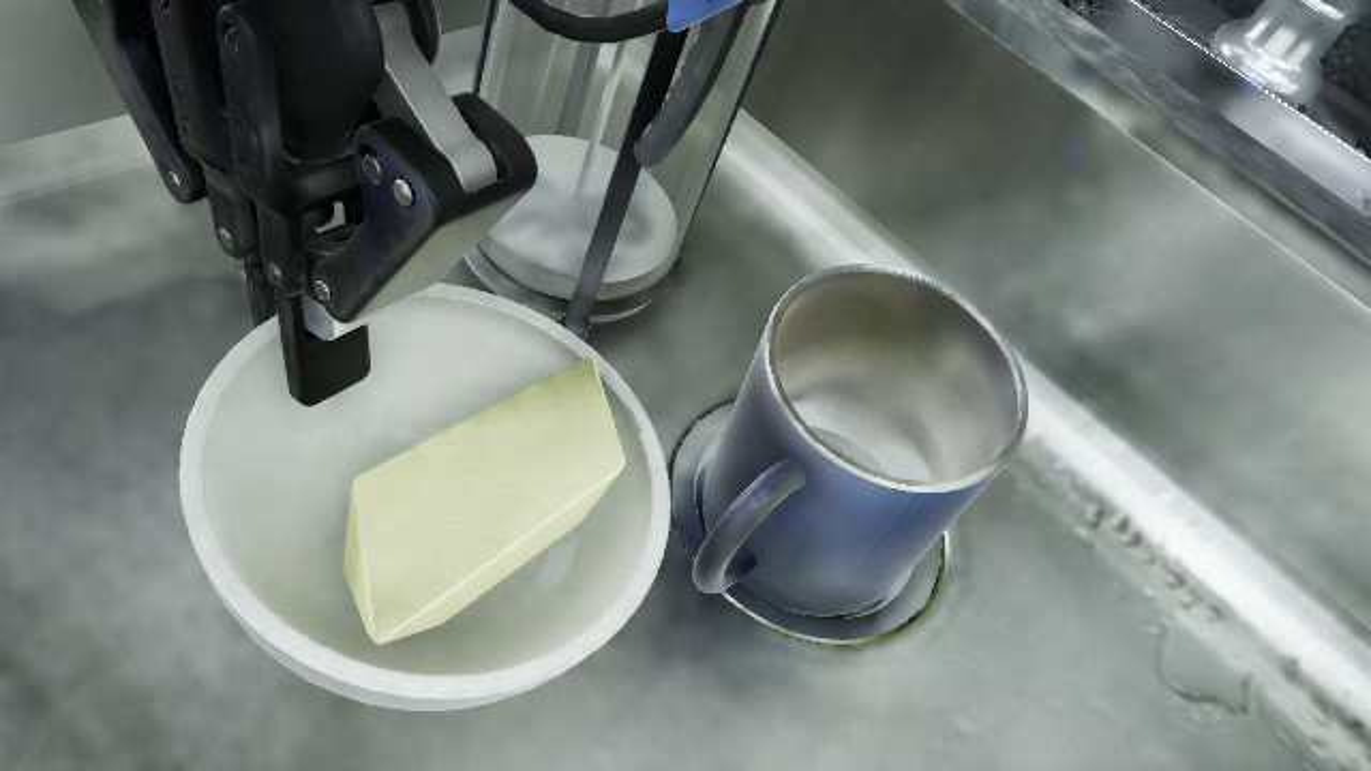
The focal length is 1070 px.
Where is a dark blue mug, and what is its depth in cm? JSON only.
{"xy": [855, 384], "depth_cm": 41.4}
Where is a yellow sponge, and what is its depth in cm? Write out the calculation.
Pixel: (465, 512)
Edges: (347, 576), (616, 436)
Size in the image = sqrt((616 - 347)^2 + (576 - 436)^2) = 303 px
Real size ≈ 7.2 cm
Distance = focal length * real size / size in the image = 1070 * 7.2 / 303 = 25.4 cm
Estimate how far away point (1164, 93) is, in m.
0.403
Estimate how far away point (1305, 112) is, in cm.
39.4
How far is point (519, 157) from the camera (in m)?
0.203
